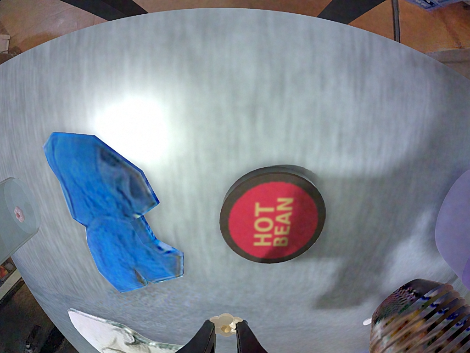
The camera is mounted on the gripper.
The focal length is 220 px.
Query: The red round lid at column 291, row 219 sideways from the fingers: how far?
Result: The TCP must translate sideways to align with the red round lid at column 291, row 219, by 0.041 m to the right.
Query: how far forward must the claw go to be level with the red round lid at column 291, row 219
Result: Only counting the approach direction, the red round lid at column 291, row 219 is forward of the fingertip plane by 0.036 m.
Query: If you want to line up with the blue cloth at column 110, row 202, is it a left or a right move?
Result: For alignment with the blue cloth at column 110, row 202, the direction of travel is left.
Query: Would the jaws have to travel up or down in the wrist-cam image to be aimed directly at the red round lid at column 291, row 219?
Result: To be aimed dead at the red round lid at column 291, row 219, I should move in my camera view up.
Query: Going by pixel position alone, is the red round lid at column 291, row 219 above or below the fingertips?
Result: The red round lid at column 291, row 219 appears above the fingertips in the photo.
